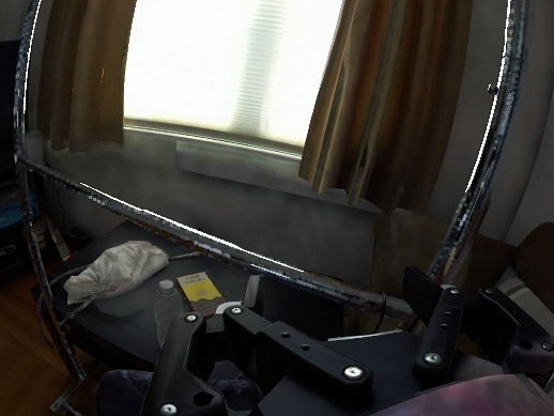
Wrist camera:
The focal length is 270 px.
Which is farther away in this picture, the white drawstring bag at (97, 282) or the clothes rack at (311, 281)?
white drawstring bag
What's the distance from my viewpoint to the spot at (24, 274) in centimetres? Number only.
106
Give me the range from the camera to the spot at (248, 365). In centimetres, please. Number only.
10
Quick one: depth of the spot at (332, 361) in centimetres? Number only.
7
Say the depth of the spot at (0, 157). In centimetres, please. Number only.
91
